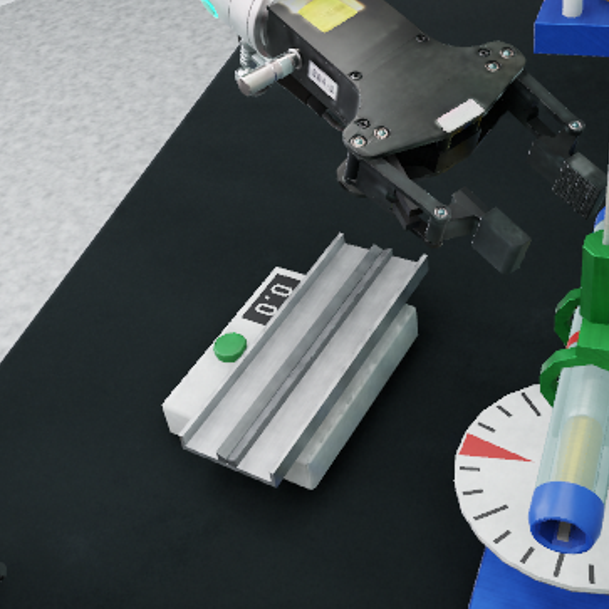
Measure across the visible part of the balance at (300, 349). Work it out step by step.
Real span ≈ 10.1 cm
Edge pixels: (241, 309), (375, 399)
Span in pixels = √((375 − 241)² + (399 − 309)²) = 161 px
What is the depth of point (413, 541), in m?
0.533
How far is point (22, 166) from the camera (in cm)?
225.4
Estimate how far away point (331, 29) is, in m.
0.430
